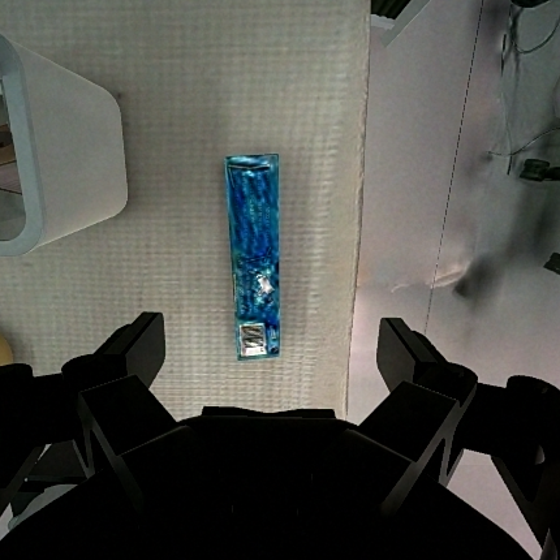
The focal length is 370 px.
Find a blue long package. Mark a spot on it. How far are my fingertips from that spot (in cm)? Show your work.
Where the fingertips would meet: pixel (271, 331), depth ≈ 15.3 cm
Blue long package: pixel (253, 262), depth ≈ 36.8 cm
Ahead = object depth - fingertip depth = 36.8 - 15.3 = 21.5 cm
Right of the fingertips ≈ -2.0 cm
Down from the fingertips ≈ -3.6 cm
Total distance = √(ahead² + right² + down²) = √(21.5² + (-2.0)² + (-3.6)²) = 21.9 cm
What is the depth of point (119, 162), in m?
0.369
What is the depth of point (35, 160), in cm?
23.6
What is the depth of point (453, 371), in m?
0.098
